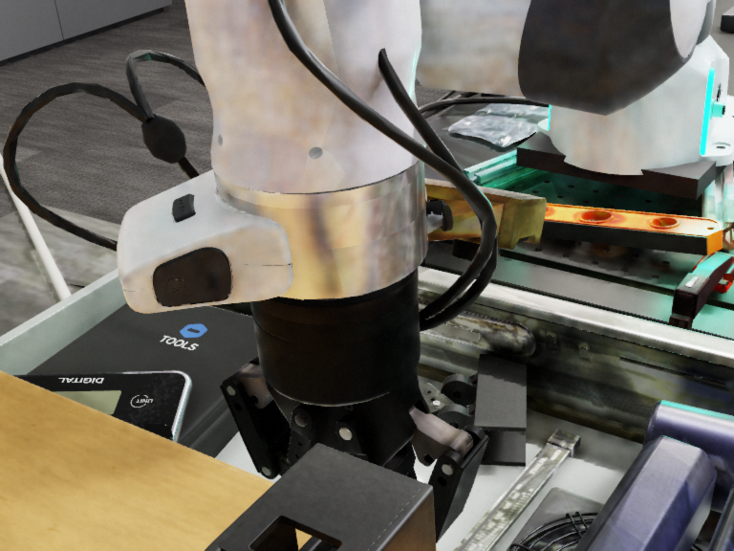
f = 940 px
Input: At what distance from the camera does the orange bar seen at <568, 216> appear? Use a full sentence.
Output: Measured from the camera, the orange bar seen at <568, 216> is 79.7cm away.
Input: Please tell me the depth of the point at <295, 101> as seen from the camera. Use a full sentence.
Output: Looking through the camera, the point at <295, 101> is about 33.4cm away.
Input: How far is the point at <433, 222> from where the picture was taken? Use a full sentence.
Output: The estimated depth of the point at <433, 222> from the camera is 40.5cm.
